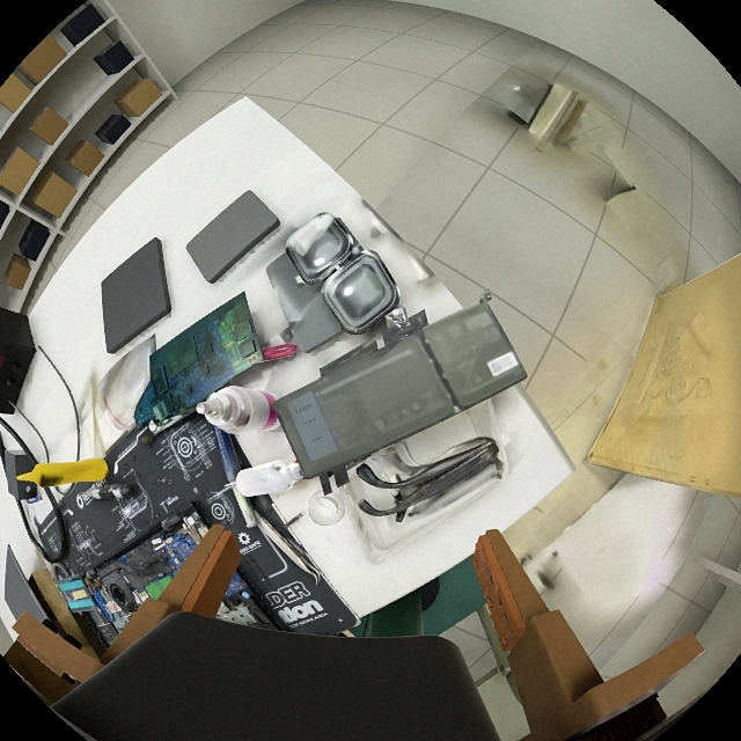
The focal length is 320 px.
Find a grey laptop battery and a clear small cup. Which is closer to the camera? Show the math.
Grey laptop battery: at (449, 359), depth ≈ 25.9 cm
Clear small cup: at (330, 512), depth ≈ 30.4 cm
Comparison: 25.9 < 30.4
Closer: grey laptop battery
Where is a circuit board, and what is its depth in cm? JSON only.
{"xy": [226, 337], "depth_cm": 31.2}
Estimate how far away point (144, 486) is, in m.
0.331
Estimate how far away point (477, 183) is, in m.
1.237
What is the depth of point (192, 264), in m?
0.365
